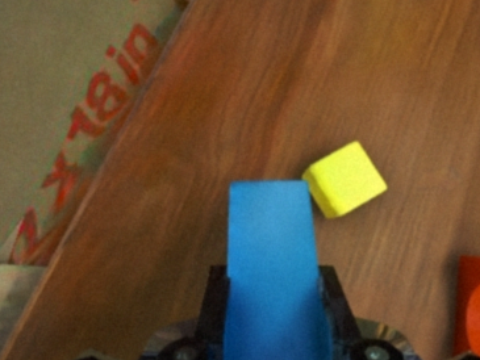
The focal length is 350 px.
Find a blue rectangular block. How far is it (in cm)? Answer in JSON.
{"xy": [263, 302], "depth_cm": 10.4}
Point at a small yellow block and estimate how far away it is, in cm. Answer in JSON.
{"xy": [339, 188], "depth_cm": 17.2}
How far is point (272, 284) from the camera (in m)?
0.11
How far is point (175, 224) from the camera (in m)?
0.20
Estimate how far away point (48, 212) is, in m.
0.20
